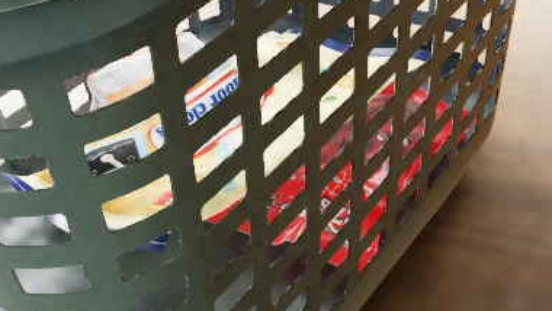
[INFO] depth to the surface at (x=462, y=77) (meters): 0.478
[INFO] measured depth of the surface at (x=95, y=272) (meters): 0.291
[INFO] the surface at (x=324, y=105) range from camera (meters): 0.548
[INFO] the surface at (x=164, y=98) depth (from camera) (meters): 0.267
[INFO] distance camera to the surface at (x=55, y=115) (meters): 0.248
[INFO] the surface at (x=281, y=115) distance from lens (meters): 0.326
